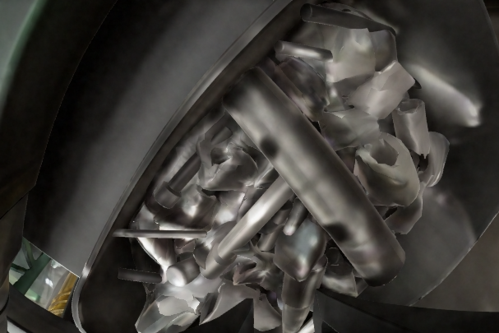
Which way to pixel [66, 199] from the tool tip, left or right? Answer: Looks like left.
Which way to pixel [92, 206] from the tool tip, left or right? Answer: Looks like left.
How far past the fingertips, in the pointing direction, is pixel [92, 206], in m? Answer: Around 0.011 m to go.
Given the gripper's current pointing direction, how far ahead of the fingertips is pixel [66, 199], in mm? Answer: Estimated 6 mm.
